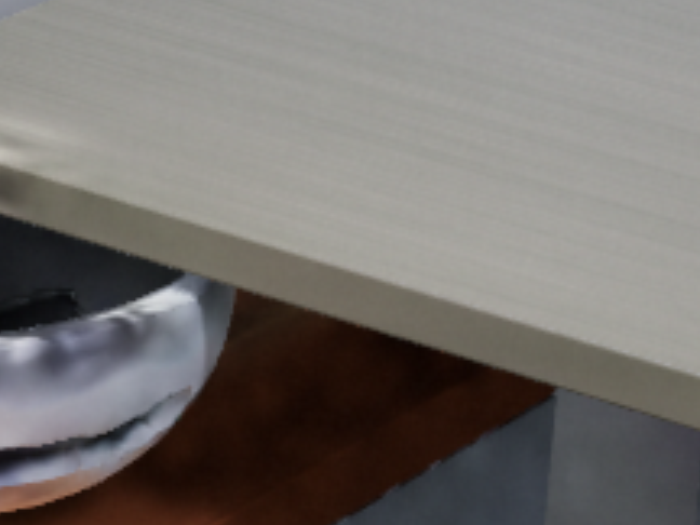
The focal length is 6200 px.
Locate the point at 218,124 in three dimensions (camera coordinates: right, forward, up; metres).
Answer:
(-0.066, 3.123, 0.069)

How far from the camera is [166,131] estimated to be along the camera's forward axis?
3.109 m

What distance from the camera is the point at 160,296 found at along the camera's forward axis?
301.5cm

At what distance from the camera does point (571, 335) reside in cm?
289.9

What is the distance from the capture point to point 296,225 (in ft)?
9.850

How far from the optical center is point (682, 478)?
12.612ft

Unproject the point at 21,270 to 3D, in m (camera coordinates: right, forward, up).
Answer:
(-0.168, 3.155, -0.004)

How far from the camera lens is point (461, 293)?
2.936 meters

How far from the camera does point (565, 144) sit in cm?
313.4

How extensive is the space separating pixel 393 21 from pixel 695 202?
0.280 metres

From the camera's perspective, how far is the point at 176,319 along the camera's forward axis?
3006 millimetres

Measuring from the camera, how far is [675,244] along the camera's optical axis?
9.895 feet

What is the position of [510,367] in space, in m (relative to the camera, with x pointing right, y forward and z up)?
(0.076, 2.922, -0.050)

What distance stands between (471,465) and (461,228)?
335mm
